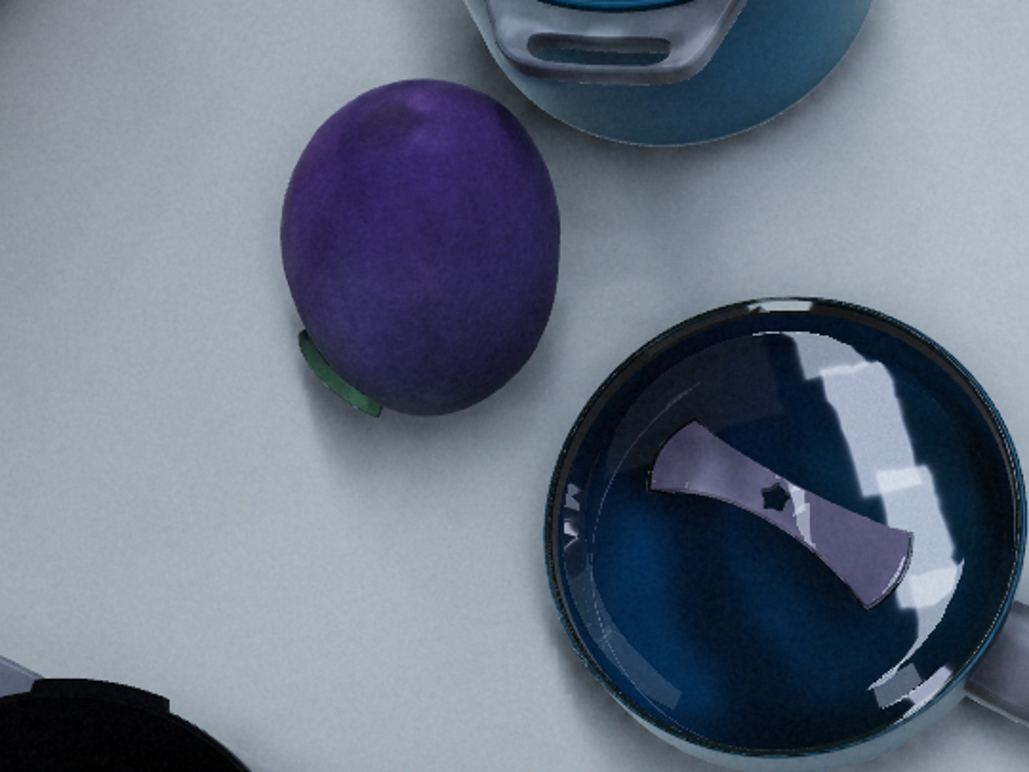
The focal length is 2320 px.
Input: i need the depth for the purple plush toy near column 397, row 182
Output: Roughly 533 millimetres from the viewpoint.
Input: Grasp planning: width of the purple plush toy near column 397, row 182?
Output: roughly 68 millimetres
